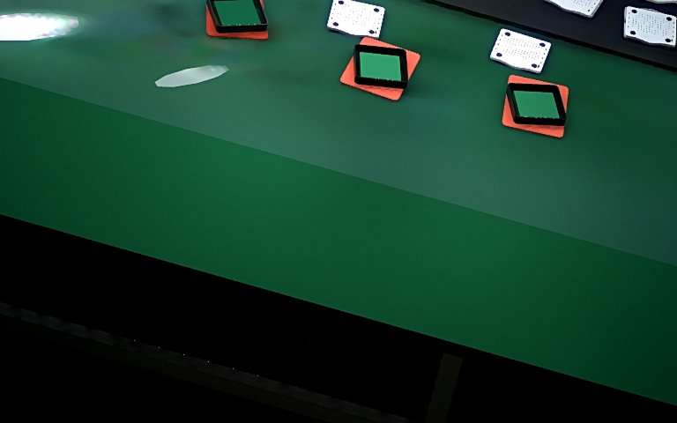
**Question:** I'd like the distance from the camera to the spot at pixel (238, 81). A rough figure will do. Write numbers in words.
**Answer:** four hundred forty-two centimetres

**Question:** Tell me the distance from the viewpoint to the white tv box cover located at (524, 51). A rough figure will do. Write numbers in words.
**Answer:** four hundred sixty-one centimetres

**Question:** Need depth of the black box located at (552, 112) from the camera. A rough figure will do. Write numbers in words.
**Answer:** four hundred forty-seven centimetres

